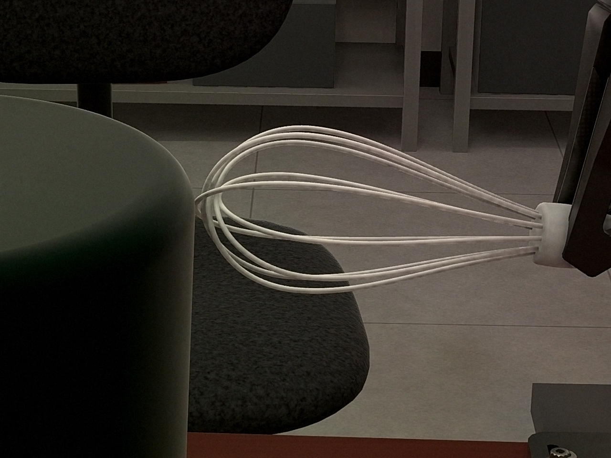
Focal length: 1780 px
How far is the white whisk at (547, 219) to pixel (26, 176), in mm? Reply in plain English. The straight-line distance between the white whisk at (547, 219) and pixel (26, 176) is 181 millimeters.
I'd like the distance from the camera to the white whisk at (547, 219). I need it in mm. Reply in plain English. The camera sees the white whisk at (547, 219) at a depth of 573 millimeters.
please estimate depth for pixel (601, 269)
I need it in mm. Reply in plain English. Pixel (601, 269) has a depth from the camera of 574 millimeters.
Is pixel (248, 360) in excess of 3000 millimeters from the lens? Write 1 for yes and 0 for no. 0
Need depth of pixel (233, 34) from the camera. I need it in mm. Reply in plain English. The camera's distance to pixel (233, 34) comes out to 1746 millimeters.
which one is more distant pixel (381, 162) or pixel (26, 176)
Reply in plain English. Between pixel (381, 162) and pixel (26, 176), the more distant from the lens is pixel (381, 162).
